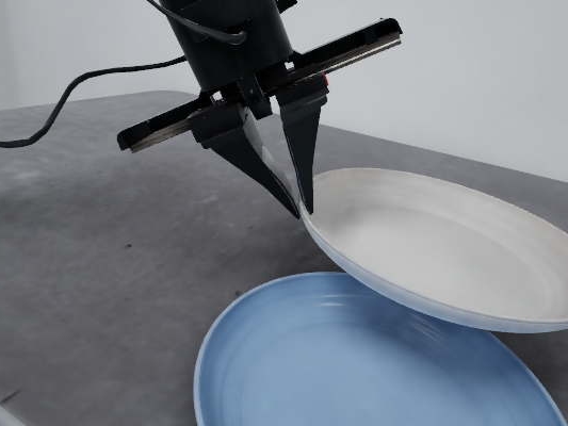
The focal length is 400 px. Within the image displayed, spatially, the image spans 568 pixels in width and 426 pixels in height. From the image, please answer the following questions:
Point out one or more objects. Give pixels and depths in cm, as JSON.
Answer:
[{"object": "white plate", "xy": [536, 263], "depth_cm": 29.1}]

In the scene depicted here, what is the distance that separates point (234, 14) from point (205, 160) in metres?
0.399

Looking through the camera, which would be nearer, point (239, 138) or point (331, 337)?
point (239, 138)

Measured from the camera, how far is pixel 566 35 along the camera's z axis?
65.5cm

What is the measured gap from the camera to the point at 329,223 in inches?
11.71

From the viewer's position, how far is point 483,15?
693mm

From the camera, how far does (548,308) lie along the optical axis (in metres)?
0.241

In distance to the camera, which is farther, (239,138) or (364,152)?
(364,152)

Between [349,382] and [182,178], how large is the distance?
345 millimetres

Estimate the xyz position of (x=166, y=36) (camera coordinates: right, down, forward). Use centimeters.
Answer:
(-29.0, -43.6, 98.3)

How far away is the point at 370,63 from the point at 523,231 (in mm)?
575

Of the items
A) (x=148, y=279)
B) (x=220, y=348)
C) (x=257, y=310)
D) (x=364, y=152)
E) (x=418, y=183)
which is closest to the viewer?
(x=220, y=348)

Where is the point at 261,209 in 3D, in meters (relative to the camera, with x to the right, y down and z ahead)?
(-0.026, -0.004, 0.458)

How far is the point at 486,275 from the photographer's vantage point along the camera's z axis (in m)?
0.268

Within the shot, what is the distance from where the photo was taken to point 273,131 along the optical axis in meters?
0.772

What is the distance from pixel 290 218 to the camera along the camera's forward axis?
44.6 centimetres

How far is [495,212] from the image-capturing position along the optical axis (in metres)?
0.339

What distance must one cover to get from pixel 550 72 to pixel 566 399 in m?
0.611
